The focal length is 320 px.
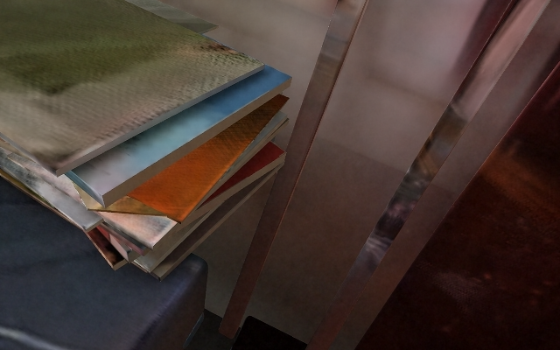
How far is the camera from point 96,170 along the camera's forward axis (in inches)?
6.64

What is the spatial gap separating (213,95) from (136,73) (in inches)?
2.25

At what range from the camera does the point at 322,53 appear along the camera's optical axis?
1.071 ft

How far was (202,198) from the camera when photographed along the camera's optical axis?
0.227 m

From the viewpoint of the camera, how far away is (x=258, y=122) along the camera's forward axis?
12.13 inches

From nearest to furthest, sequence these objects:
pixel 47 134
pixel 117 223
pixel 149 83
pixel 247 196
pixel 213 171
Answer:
pixel 47 134
pixel 117 223
pixel 149 83
pixel 213 171
pixel 247 196

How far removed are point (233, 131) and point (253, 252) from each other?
232 millimetres

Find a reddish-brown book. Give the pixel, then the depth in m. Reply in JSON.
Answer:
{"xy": [108, 248], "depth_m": 0.230}

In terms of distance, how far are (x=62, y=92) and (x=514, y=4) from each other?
347 mm

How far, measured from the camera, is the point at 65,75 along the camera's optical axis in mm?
210

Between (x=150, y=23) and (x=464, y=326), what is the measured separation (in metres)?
0.514

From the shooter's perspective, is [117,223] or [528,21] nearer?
[117,223]

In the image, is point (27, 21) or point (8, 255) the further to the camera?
point (27, 21)

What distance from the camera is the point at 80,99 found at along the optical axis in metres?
0.195

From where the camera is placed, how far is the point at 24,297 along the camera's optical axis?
215 millimetres

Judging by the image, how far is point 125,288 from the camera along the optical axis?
0.788ft

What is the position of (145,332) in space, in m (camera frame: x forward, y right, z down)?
(0.221, -0.094, 0.111)

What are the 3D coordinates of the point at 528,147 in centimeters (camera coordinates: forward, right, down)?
(30.6, 24.1, -2.7)
